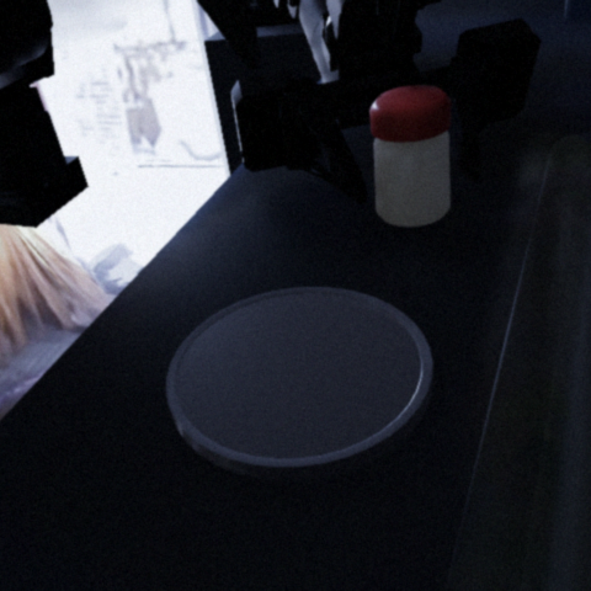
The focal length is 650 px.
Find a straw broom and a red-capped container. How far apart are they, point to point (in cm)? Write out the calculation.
Straw broom: pixel (52, 297), depth ≈ 174.0 cm
Red-capped container: pixel (400, 118), depth ≈ 33.3 cm
Offset in the image plane ≈ 52.8 cm
Depth offset = 174.0 - 33.3 = 140.7 cm
Distance = √(offset in the image plane² + depth offset²) = √(52.8² + 140.7²) = 150.3 cm
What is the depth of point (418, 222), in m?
0.364
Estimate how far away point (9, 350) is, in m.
1.731
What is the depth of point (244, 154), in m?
0.428
